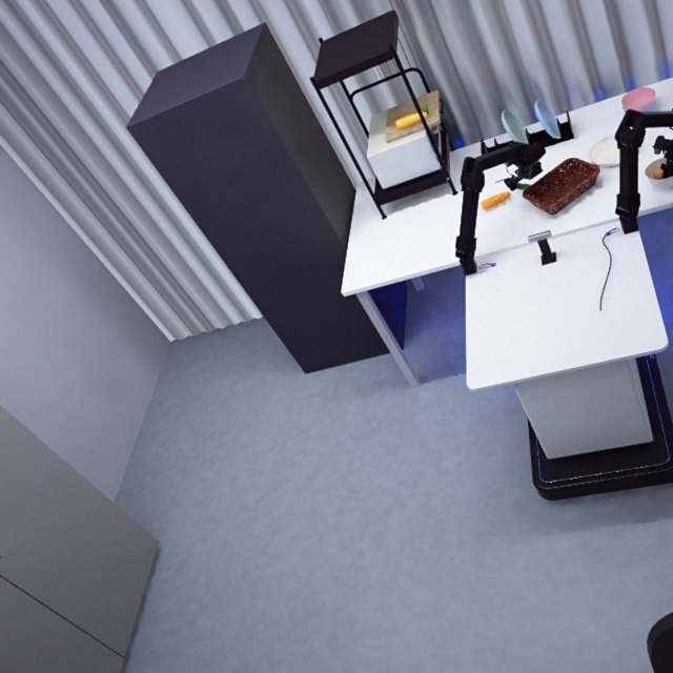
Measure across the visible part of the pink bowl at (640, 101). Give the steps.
Actual size: about 15.1 cm
Edge pixels: (621, 98), (655, 98)
Apparent size = 655 - 621 = 34 px
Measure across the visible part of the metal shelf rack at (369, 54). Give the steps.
Actual size: about 78.4 cm
Edge pixels: (346, 30), (417, 192)
Apparent size = sqrt((417 - 346)^2 + (192 - 30)^2) = 177 px
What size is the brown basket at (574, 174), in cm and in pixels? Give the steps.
Actual size: about 29.3 cm
Edge pixels: (535, 206), (590, 164)
Apparent size = sqrt((590 - 535)^2 + (206 - 164)^2) = 69 px
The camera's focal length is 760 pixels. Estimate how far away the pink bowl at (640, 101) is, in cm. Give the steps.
Distance = focal length * actual size / apparent size = 760 * 15.1 / 34 = 337.5 cm
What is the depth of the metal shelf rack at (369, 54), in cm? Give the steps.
Distance = focal length * actual size / apparent size = 760 * 78.4 / 177 = 336.6 cm
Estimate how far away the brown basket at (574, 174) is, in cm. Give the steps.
Distance = focal length * actual size / apparent size = 760 * 29.3 / 69 = 322.7 cm
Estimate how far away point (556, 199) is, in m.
3.174
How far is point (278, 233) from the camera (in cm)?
364.7
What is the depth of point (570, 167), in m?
3.236
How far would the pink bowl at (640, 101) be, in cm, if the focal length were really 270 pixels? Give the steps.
Distance = focal length * actual size / apparent size = 270 * 15.1 / 34 = 119.9 cm
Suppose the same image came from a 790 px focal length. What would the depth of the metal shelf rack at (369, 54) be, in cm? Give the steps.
Distance = focal length * actual size / apparent size = 790 * 78.4 / 177 = 349.9 cm
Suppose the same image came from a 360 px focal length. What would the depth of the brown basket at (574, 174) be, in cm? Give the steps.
Distance = focal length * actual size / apparent size = 360 * 29.3 / 69 = 152.9 cm
